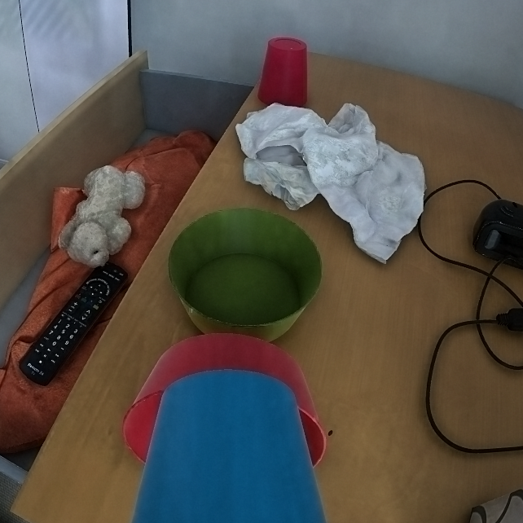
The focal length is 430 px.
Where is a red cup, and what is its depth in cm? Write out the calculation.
Pixel: (273, 88)
Endpoints: (261, 72), (307, 72)
Apparent size = 307 - 261 = 46 px
True size ≈ 6.4 cm
Depth = focal length × true size / apparent size = 430 × 6.4 / 46 = 59.8 cm
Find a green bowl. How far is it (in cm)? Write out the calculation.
Pixel: (230, 292)
Endpoints: (167, 263), (320, 282)
Apparent size = √((320 - 167)² + (282 - 263)²) = 154 px
True size ≈ 12.1 cm
Depth = focal length × true size / apparent size = 430 × 12.1 / 154 = 33.8 cm
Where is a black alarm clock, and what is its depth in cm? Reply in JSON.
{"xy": [521, 222], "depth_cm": 38.1}
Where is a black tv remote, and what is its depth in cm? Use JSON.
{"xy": [102, 289], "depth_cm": 59.5}
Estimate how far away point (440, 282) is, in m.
0.38
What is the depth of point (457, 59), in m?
0.72
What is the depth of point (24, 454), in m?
0.46
